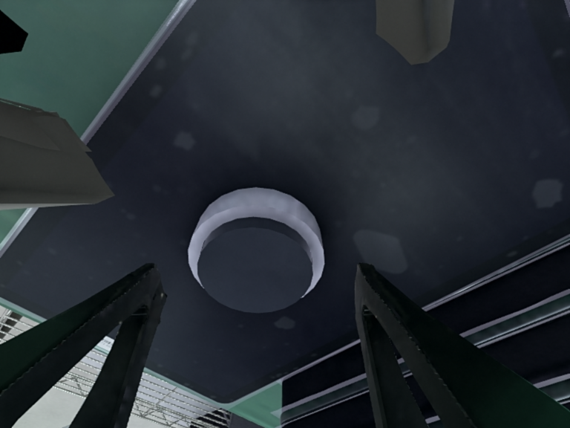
I need the approach-axis distance from the fingertips to the black slab at (515, 320). Report lengths in millimeters.
=> 19
What forward distance along the tool axis separates the fingertips from the spot at pixel (542, 335)? Report lengths in millimeters.
=> 9
Give me the side offset to the spot at pixel (474, 265), measured from the fingertips. Report lengths in millimeters. Positive means right.
=> 94
Compared with the jaws, is the black slab at (515, 320) on the left or the right?
=> right
how far do I still have to push forward to be even with the spot at pixel (243, 390)
Report lengths in millimeters.
=> 20
